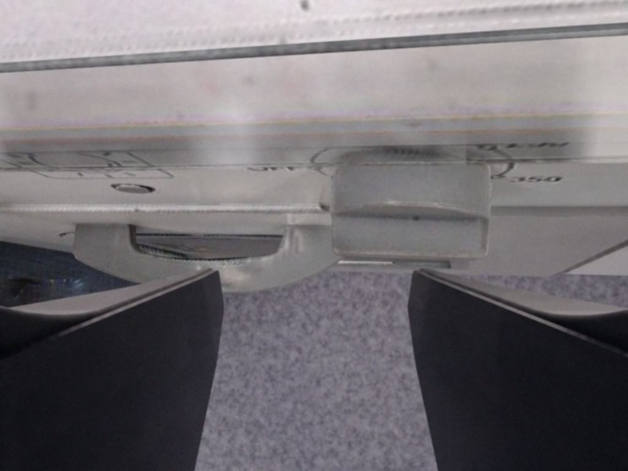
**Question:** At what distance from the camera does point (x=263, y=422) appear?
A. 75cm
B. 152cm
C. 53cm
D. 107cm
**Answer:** A.

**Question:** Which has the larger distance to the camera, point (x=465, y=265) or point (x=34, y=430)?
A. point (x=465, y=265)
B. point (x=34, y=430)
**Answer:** A.

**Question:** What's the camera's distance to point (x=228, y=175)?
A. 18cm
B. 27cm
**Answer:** A.

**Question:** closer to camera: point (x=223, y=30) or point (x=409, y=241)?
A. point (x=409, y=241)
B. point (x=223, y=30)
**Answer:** B.

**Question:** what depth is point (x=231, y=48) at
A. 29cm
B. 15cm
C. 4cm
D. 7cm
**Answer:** D.

